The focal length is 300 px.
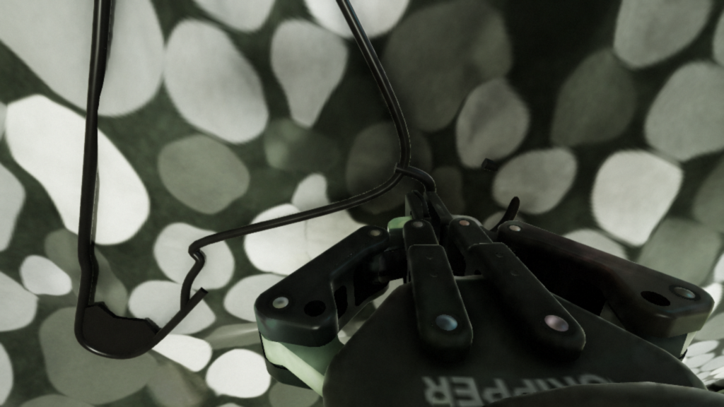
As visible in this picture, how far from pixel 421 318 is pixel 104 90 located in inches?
7.07

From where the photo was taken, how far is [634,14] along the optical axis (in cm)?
12.9

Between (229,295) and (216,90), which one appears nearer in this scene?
(216,90)

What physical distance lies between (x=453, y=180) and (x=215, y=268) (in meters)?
0.157

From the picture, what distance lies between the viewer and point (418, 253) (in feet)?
0.314

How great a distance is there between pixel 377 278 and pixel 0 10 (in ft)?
0.681

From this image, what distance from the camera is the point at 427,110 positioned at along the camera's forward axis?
15.5 cm

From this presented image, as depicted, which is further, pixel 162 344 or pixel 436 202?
pixel 162 344

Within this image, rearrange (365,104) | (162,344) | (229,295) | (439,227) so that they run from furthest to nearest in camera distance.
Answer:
(162,344) > (229,295) > (365,104) > (439,227)

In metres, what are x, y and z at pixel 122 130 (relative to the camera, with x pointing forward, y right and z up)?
(0.152, -0.122, 0.037)

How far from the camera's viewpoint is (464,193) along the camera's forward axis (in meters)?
0.179

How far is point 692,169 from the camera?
14.7cm

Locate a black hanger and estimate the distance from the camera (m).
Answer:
(118,331), 0.205 m

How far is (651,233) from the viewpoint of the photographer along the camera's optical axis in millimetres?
157

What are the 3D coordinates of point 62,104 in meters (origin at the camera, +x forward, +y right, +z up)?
(0.152, -0.152, 0.050)

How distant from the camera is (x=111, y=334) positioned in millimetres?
206

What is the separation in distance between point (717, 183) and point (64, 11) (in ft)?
1.069

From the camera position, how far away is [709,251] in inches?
6.55
